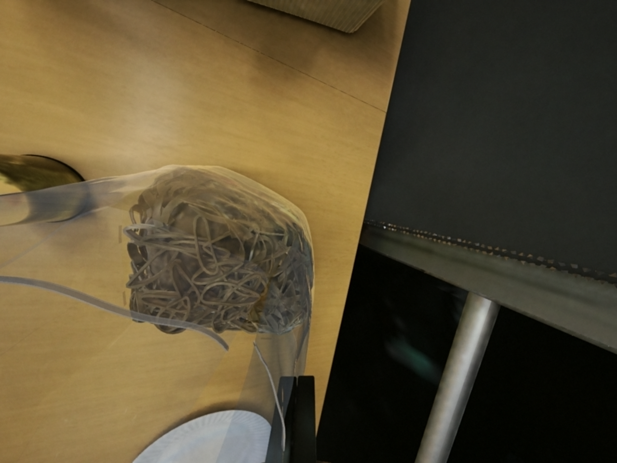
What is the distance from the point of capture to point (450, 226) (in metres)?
0.25

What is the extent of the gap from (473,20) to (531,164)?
0.710 ft

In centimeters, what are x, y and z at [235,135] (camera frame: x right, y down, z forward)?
(-9.2, -12.2, 24.6)

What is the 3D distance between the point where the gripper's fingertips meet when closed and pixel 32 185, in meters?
0.24

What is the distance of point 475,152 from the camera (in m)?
0.24

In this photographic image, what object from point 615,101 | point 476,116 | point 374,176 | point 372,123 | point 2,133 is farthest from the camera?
point 374,176

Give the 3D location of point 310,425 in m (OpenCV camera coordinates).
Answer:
(0.001, 0.064, 0.064)

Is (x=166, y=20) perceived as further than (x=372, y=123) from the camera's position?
No

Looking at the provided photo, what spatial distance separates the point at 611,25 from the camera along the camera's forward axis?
158 millimetres

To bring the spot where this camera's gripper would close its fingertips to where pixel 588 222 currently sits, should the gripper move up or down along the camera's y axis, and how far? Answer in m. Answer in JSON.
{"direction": "up", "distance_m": 0.079}

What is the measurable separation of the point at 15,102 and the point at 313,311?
0.41 m

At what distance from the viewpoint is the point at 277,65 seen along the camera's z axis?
9.77 inches

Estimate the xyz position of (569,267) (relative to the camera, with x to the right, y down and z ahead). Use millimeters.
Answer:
(223, 31, 165)

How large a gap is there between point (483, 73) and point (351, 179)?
19.7 cm

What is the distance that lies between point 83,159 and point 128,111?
67 mm

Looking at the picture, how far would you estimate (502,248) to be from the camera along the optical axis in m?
0.20

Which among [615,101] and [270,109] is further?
[270,109]

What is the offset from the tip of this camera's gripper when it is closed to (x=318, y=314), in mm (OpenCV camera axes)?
(25, 81, 273)

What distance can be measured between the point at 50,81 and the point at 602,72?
1.575 feet

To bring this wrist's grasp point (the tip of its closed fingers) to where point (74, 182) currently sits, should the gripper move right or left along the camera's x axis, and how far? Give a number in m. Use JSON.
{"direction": "left", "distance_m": 0.221}

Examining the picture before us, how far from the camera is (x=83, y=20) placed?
178mm

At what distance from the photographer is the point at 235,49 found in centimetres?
22.8

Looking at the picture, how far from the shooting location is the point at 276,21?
0.24 meters

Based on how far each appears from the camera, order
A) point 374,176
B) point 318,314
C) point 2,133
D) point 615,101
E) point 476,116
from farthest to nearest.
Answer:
point 374,176, point 318,314, point 476,116, point 2,133, point 615,101

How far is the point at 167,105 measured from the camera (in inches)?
8.41

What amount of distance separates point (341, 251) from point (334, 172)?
13.6cm

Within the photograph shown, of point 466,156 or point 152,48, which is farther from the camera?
point 466,156
